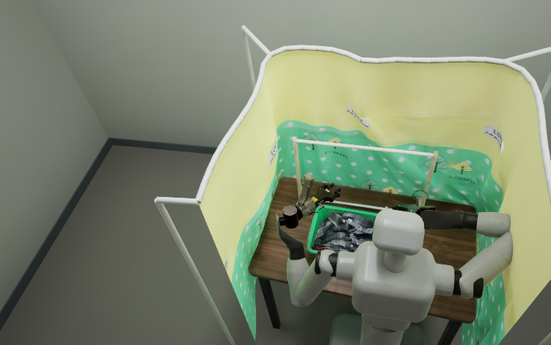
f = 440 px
camera-to-surface at 188,185 distance: 344 centimeters
the clothing rack seen at 422,200 or the surface at 191,196 in front: the clothing rack seen at 422,200
the surface at 273,33 camera distance: 262 centimeters
closer to viewer the surface at 120,241 vs the surface at 241,40: the surface at 241,40
the surface at 291,322 depth from viewpoint: 265 centimeters
depth at the surface at 420,335: 226 centimeters
straight-line distance the surface at 291,322 to the surface at 420,335: 76 centimeters
